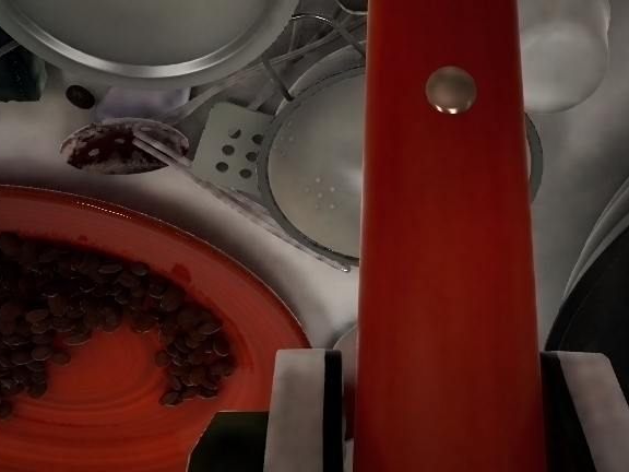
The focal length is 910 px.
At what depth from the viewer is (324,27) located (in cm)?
31.0

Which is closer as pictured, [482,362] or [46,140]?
[482,362]

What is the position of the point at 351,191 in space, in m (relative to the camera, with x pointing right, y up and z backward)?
(0.014, 0.017, -0.351)

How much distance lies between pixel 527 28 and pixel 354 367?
0.693 feet

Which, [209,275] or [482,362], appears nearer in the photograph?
[482,362]

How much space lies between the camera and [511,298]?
78 mm

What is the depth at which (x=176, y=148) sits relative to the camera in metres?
0.347

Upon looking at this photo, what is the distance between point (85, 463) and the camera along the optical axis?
513 mm

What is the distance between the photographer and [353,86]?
0.322 meters

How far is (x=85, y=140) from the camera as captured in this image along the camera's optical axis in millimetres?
337

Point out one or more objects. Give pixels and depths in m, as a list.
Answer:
- metal utensil (181, 111): 0.331 m

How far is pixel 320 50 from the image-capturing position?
12.64 inches

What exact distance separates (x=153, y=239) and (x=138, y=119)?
0.060 metres

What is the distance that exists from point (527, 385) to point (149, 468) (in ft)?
1.512

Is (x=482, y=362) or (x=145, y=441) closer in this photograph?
(x=482, y=362)

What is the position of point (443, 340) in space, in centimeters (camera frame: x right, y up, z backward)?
(1.1, -0.9, -7.7)

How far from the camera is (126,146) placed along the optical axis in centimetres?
34.9

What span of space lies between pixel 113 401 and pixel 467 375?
43.1 centimetres
